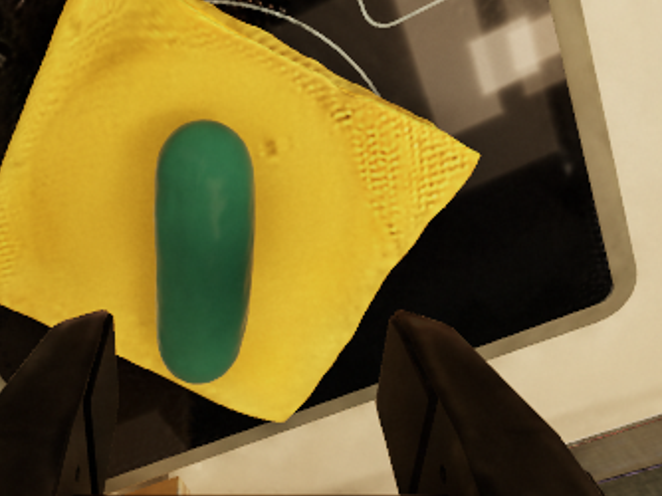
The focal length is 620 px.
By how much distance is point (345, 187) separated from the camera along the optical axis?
16.5 cm

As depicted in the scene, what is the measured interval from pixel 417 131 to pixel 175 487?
0.14 metres

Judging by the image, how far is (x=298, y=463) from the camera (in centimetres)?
22.0

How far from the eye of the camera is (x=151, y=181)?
0.15 meters

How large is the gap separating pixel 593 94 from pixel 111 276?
13.3cm

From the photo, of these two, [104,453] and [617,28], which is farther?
[617,28]

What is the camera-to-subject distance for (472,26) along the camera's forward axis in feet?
0.52

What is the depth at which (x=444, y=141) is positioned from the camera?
6.07 inches

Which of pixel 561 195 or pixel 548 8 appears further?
pixel 561 195

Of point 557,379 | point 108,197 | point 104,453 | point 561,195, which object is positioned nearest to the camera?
point 104,453

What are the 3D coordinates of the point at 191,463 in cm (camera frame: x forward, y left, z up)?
(20.8, 4.8, -7.4)

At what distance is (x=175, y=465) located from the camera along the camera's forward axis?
0.680 feet

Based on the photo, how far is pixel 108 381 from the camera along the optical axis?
0.11 meters

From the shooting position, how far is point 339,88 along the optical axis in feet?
0.50

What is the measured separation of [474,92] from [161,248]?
8.8cm

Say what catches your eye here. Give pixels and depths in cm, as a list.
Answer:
- green rounded cylinder (207,239): 13.8 cm

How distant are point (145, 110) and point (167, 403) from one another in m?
0.10

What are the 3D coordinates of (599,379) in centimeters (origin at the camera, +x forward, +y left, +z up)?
(22.0, -8.4, -4.3)
